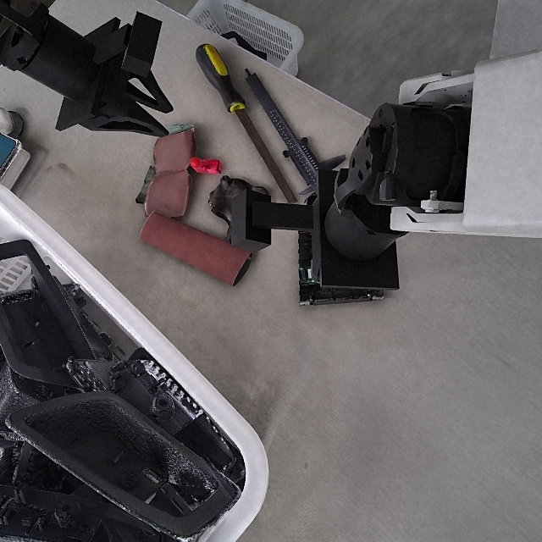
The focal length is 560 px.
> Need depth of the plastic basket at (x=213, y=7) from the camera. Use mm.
1592 millimetres
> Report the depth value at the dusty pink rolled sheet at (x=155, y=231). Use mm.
695 millimetres
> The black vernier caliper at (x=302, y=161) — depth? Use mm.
676 millimetres
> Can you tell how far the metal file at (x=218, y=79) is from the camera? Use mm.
717 millimetres
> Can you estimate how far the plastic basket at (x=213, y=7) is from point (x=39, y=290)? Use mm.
1226 millimetres
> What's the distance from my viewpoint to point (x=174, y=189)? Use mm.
703 millimetres
